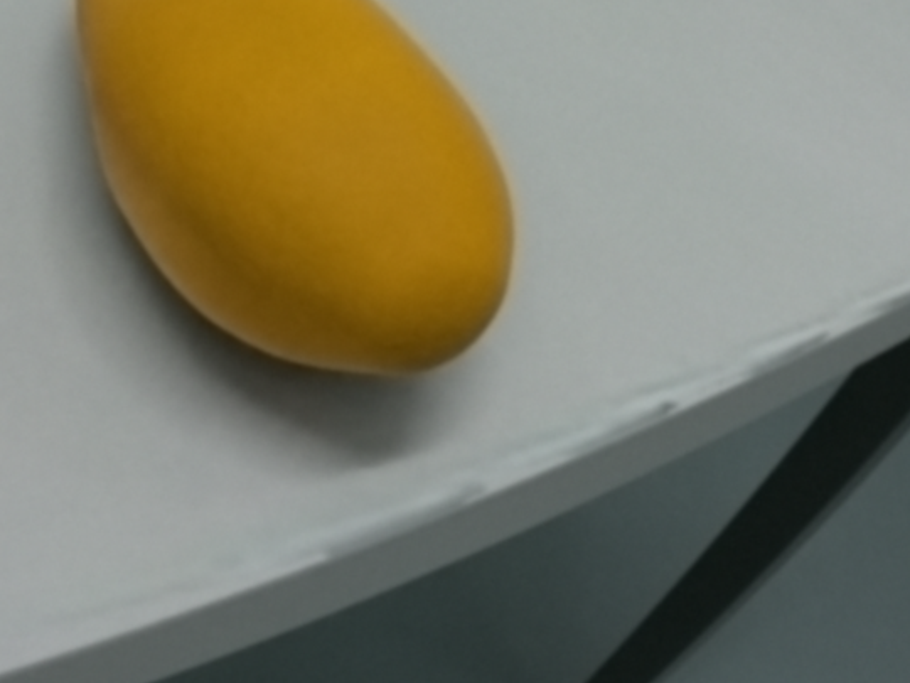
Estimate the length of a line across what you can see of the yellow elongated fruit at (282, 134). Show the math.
Real span ~ 5.3 cm
Edges: (155, 261), (396, 21)
Span in the image = sqrt((396 - 155)**2 + (261 - 21)**2) = 340 px
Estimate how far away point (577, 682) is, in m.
0.924
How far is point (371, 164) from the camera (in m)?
0.139
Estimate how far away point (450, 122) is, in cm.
14.8
